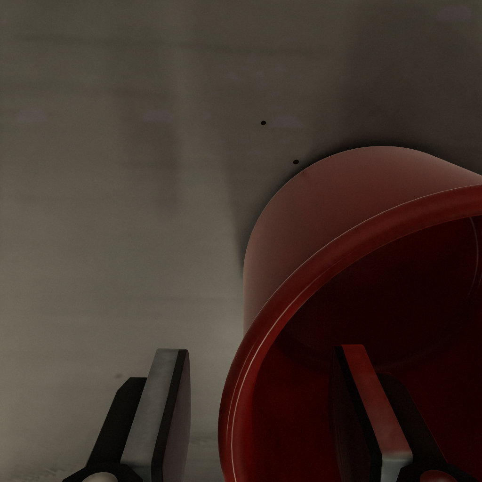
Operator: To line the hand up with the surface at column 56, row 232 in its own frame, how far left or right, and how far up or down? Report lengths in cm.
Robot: 6.3 cm left, then 1.9 cm up
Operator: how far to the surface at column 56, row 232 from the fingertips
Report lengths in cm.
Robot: 8.4 cm
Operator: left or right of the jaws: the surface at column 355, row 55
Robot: Right
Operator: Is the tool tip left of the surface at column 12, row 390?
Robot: No
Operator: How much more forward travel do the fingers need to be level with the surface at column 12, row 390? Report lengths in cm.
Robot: 5.3 cm
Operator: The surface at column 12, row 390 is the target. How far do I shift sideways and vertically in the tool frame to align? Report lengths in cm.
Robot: 8.6 cm left, then 4.0 cm down
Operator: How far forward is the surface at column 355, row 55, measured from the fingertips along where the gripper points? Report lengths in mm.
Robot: 52 mm
